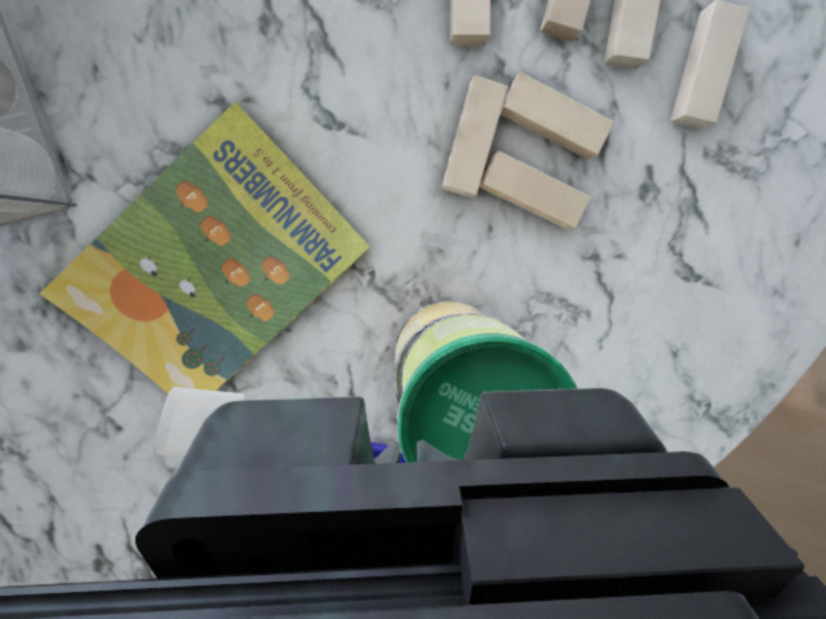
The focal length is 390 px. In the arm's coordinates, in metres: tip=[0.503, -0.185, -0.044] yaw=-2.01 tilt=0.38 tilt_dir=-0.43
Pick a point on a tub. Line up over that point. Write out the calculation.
Tub: pixel (445, 310)
Going straight down, the gripper lands at: (407, 423)
Gap right in the picture ≈ 0.030 m
Gap up in the picture ≈ 0.038 m
Picture right, in the arm's axes = (cos(yaw), sin(yaw)) = (cos(-2.01), sin(-2.01)) = (-0.425, -0.905)
Picture up, in the arm's axes = (-sin(yaw), cos(yaw)) = (0.905, -0.425)
Move = gap right · picture right + gap up · picture up = 0.030 · (-0.425, -0.905) + 0.038 · (0.905, -0.425) = (0.022, -0.043) m
Goal = tip + move = (0.503, -0.185) + (0.022, -0.043) = (0.525, -0.228) m
Distance to move = √(0.022² + (-0.043)²) = 0.048 m
Lined up to begin with (within 0.02 m)? 0.048 ≥ 0.02, so no
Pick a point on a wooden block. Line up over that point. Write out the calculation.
Wooden block: pixel (527, 108)
Going straight down, the gripper lands at: (407, 423)
Gap right in the picture ≈ 0.089 m
Gap up in the picture ≈ 0.173 m
Picture right, in the arm's axes = (cos(yaw), sin(yaw)) = (cos(-2.01), sin(-2.01)) = (-0.425, -0.905)
Picture up, in the arm's axes = (-sin(yaw), cos(yaw)) = (0.905, -0.425)
Move = gap right · picture right + gap up · picture up = 0.089 · (-0.425, -0.905) + 0.173 · (0.905, -0.425) = (0.119, -0.154) m
Goal = tip + move = (0.503, -0.185) + (0.119, -0.154) = (0.622, -0.339) m
Distance to move = √(0.119² + (-0.154)²) = 0.195 m
Lined up to begin with (within 0.02 m)? 0.195 ≥ 0.02, so no
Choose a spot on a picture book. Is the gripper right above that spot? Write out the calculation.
Picture book: pixel (195, 261)
Going straight down, the gripper lands at: (407, 423)
Gap right in the picture ≈ -0.147 m
Gap up in the picture ≈ 0.073 m
Picture right, in the arm's axes = (cos(yaw), sin(yaw)) = (cos(-2.01), sin(-2.01)) = (-0.425, -0.905)
Picture up, in the arm's axes = (-sin(yaw), cos(yaw)) = (0.905, -0.425)
Move = gap right · picture right + gap up · picture up = -0.147 · (-0.425, -0.905) + 0.073 · (0.905, -0.425) = (0.129, 0.102) m
Goal = tip + move = (0.503, -0.185) + (0.129, 0.102) = (0.632, -0.083) m
Distance to move = √(0.129² + 0.102²) = 0.164 m
Lined up (within 0.02 m)? 0.164 ≥ 0.02, so no
